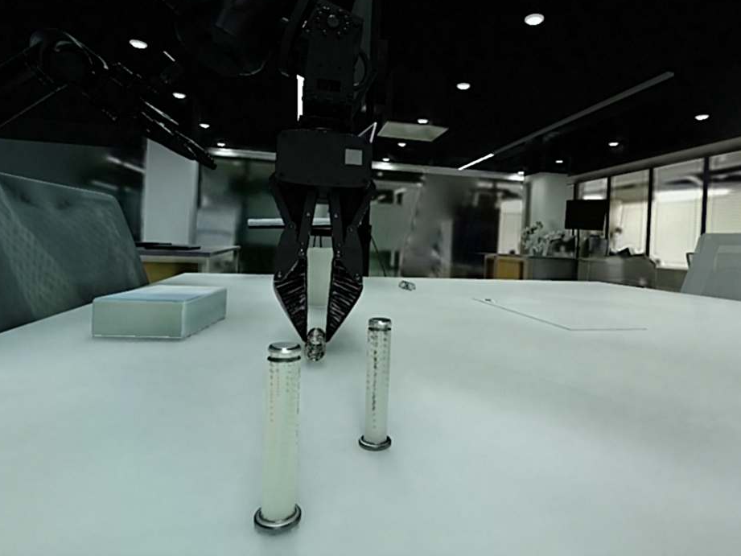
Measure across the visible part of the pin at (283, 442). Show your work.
Actual span ≈ 5.9 cm
Edges: (276, 533), (291, 342)
Apparent span = √((291 - 276)² + (533 - 342)²) = 192 px
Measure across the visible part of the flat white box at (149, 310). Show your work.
Actual span ≈ 13.3 cm
Edges: (92, 309), (226, 312)
Apparent span = √((226 - 92)² + (312 - 309)²) = 134 px
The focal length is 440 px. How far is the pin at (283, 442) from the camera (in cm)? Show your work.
Depth = focal length × actual span / apparent span = 440 × 5.9 / 192 = 13.5 cm
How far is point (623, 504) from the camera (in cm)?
16.3
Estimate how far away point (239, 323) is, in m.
0.474
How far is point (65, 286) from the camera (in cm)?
56.6
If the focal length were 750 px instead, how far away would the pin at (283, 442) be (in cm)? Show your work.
Depth = focal length × actual span / apparent span = 750 × 5.9 / 192 = 23.0 cm
